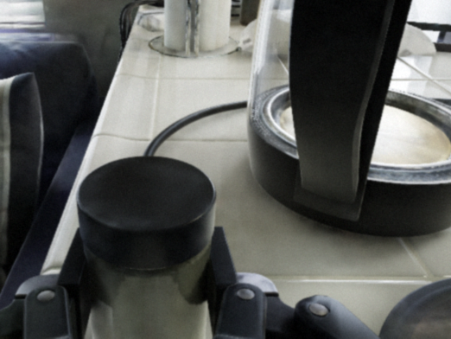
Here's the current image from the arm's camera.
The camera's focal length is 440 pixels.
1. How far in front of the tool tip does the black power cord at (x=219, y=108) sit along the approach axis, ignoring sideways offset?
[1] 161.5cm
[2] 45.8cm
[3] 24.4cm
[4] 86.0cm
[3] 24.4cm
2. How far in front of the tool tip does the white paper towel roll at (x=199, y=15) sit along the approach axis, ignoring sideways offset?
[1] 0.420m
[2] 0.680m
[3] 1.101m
[1] 0.420m
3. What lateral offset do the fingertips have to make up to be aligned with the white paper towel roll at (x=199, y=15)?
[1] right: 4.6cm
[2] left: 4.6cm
[1] right: 4.6cm
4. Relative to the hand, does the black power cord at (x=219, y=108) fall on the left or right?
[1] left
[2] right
[2] right
